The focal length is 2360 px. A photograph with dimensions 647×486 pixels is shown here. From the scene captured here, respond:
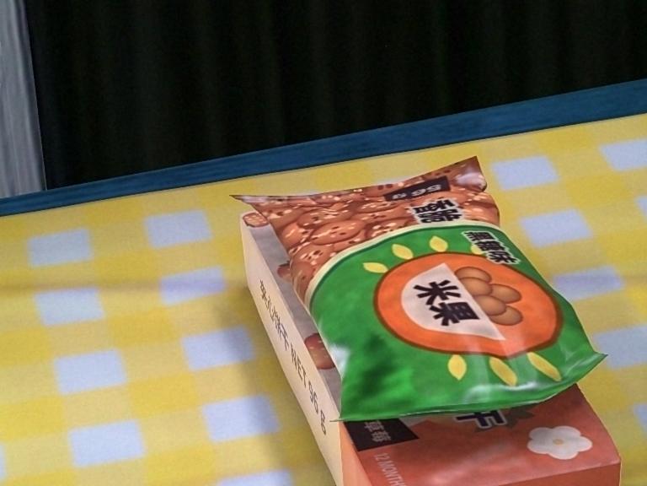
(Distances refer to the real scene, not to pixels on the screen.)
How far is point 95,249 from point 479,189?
0.645 feet

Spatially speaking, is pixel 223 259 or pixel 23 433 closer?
pixel 23 433

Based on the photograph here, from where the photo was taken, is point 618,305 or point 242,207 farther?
point 242,207

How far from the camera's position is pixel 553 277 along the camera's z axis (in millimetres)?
1013

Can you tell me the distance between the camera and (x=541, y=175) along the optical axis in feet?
3.596

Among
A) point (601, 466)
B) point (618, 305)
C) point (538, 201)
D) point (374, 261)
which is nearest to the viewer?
point (601, 466)

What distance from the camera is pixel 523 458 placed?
82.7cm

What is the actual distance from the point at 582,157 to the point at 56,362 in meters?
0.279

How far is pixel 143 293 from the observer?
3.375ft

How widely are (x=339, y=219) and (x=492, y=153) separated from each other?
0.190 metres

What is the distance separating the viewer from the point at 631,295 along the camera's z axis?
99.6 centimetres

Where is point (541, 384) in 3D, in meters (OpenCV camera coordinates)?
(0.077, 0.050, 0.837)

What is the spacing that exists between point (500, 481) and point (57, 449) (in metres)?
0.201

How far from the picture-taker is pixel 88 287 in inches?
40.80

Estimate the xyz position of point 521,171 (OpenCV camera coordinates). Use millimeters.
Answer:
(92, -33, 1101)

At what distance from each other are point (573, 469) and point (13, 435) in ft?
0.796

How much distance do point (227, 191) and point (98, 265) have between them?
3.26 inches

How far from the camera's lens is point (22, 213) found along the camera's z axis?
43.44 inches

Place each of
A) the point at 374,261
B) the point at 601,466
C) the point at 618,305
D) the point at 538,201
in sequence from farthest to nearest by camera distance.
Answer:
the point at 538,201, the point at 618,305, the point at 374,261, the point at 601,466

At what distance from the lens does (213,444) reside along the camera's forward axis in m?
0.924

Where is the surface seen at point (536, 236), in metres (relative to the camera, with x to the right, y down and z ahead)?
(0.094, -0.003, 1.047)

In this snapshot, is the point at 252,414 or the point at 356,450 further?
the point at 252,414

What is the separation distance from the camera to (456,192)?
0.961 metres
